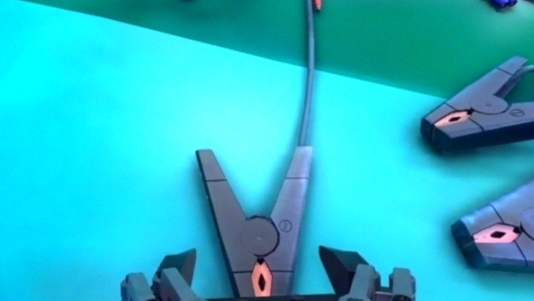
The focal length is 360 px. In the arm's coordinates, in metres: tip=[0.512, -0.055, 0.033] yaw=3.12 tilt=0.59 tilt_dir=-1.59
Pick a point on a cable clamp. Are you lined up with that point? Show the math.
Cable clamp: at (479, 122)
Going straight down, the gripper lands at: (256, 251)
Error right in the image ≈ 0.165 m
Error up in the image ≈ 0.086 m
Image right, in the arm's axes = (cos(yaw), sin(yaw)) = (cos(3.12), sin(3.12)) = (-1.000, 0.022)
Image up, in the arm's axes = (-sin(yaw), cos(yaw)) = (-0.022, -1.000)
Move = error right × image right + error up × image up = 0.165 × (-1.000, 0.022) + 0.086 × (-0.022, -1.000) = (-0.167, -0.082) m
New position = tip + move = (0.512, -0.055) + (-0.167, -0.082) = (0.345, -0.137) m
Distance to move = √((-0.167)² + (-0.082)²) = 0.186 m
Lined up (within 0.02 m)? 0.186 ≥ 0.02, so no
